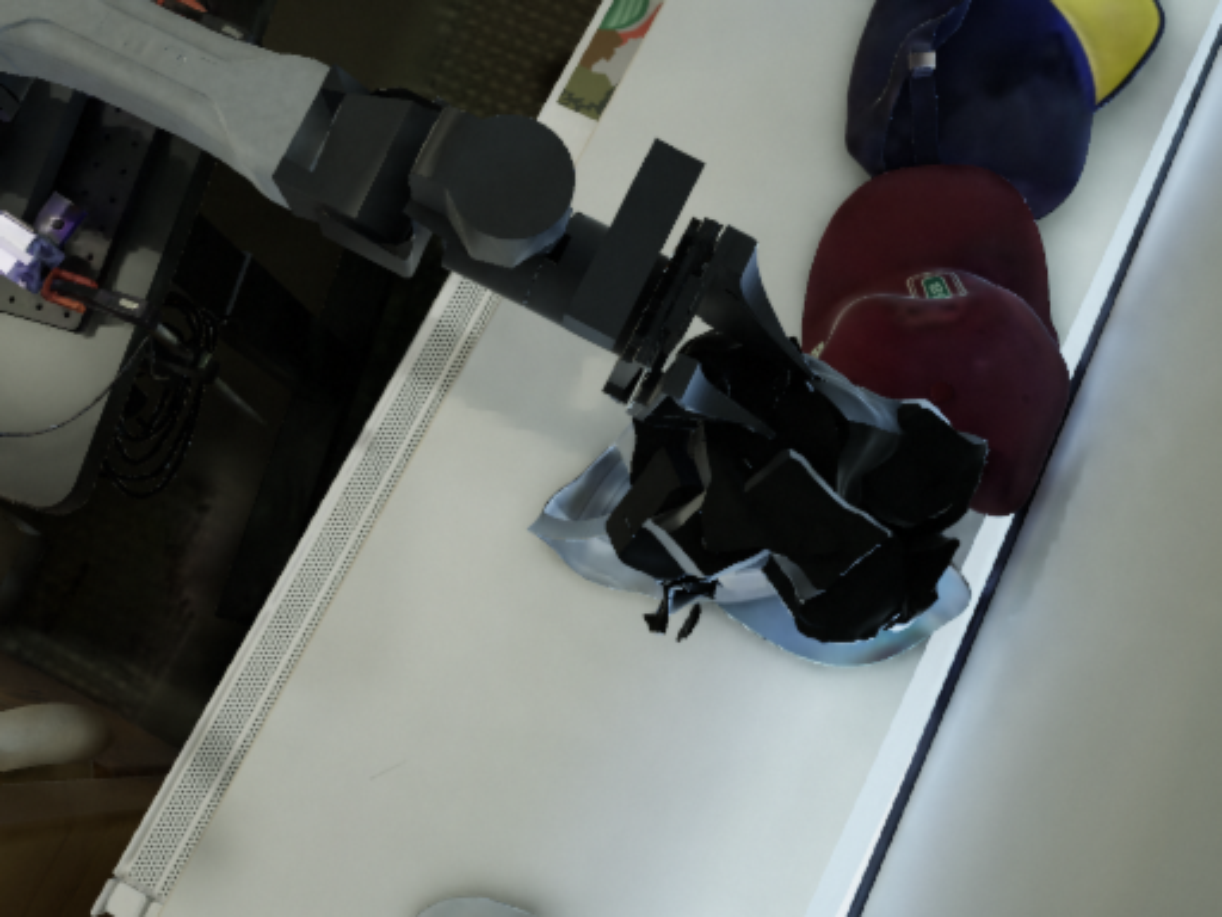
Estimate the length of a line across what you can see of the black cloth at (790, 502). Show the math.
True size ≈ 19.5 cm
Endpoints: (630, 461), (959, 545)
Size in the image = √((959 − 630)² + (545 − 461)²) = 340 px
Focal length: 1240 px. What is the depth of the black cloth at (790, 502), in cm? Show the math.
Depth = focal length × true size ÷ size in the image = 1240 × 19.5 ÷ 340 = 71.1 cm
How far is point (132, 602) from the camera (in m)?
1.734
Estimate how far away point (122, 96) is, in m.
0.626
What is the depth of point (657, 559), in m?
0.711
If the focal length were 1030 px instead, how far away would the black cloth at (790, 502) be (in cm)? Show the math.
Depth = focal length × true size ÷ size in the image = 1030 × 19.5 ÷ 340 = 59.1 cm
